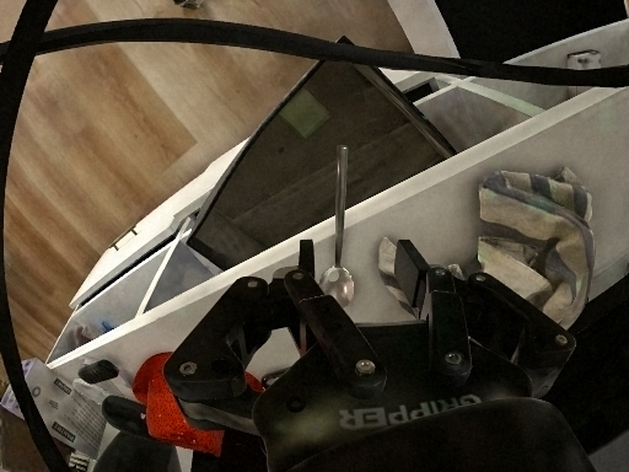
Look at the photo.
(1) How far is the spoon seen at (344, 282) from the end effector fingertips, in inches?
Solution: About 4.5 inches.
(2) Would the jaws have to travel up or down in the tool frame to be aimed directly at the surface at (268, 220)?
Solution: Down.
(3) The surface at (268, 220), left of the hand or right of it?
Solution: Left.
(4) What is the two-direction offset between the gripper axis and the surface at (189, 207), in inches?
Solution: 9.2 inches left and 2.9 inches down.
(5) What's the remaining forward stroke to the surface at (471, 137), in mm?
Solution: About 269 millimetres.
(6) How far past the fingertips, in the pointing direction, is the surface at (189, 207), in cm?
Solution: About 32.6 centimetres.
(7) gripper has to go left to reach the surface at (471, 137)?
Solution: No.
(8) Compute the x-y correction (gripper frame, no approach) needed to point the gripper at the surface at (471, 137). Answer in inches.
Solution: 8.7 inches right and 2.2 inches up.
